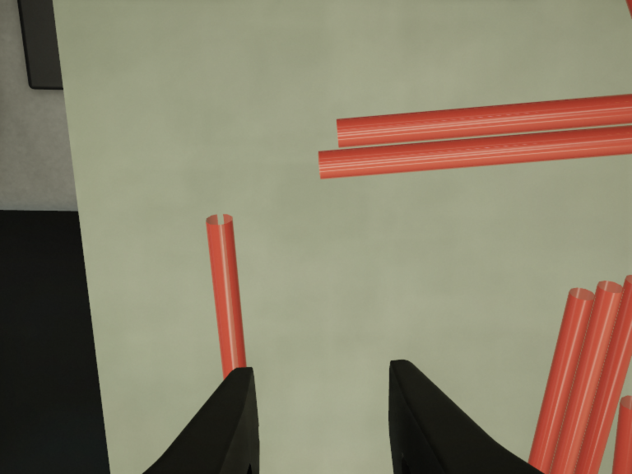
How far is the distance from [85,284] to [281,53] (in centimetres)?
93.0

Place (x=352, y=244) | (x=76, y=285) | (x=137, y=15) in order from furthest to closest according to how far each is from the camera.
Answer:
(x=76, y=285) > (x=352, y=244) > (x=137, y=15)

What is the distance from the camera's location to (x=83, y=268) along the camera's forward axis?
39.42 inches

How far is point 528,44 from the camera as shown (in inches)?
5.52

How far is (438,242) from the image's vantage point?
15.8 centimetres

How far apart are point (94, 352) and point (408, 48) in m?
0.999

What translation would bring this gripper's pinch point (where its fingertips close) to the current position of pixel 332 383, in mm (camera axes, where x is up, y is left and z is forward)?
(-9, -3, 56)

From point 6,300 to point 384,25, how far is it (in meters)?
0.991

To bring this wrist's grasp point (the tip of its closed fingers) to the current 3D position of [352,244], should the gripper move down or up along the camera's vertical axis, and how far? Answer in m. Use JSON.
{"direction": "up", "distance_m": 0.023}

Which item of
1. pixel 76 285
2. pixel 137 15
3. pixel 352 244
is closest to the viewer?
pixel 137 15

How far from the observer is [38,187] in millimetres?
732

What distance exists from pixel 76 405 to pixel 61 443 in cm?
7.8

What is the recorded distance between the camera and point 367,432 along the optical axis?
17.9cm

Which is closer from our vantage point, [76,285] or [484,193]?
[484,193]

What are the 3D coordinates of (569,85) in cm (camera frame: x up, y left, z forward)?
(2.9, -4.9, 14.4)

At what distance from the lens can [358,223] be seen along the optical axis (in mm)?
155

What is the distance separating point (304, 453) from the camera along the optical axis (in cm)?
18.1

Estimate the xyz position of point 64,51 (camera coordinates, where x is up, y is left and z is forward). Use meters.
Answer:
(0.034, 0.047, 0.137)

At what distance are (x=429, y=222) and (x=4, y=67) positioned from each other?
62.8 centimetres

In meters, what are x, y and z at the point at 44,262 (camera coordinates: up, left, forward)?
(-0.035, 0.363, 0.995)

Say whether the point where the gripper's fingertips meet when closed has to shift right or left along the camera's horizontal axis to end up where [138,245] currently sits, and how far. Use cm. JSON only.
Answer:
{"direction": "left", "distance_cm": 3.8}

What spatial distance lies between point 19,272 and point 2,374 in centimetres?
17.2

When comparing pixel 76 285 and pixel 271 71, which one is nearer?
pixel 271 71

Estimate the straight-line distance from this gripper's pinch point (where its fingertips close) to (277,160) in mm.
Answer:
52

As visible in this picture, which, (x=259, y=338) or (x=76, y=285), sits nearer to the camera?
(x=259, y=338)

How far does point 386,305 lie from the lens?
0.164 m

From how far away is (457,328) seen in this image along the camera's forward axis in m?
0.167
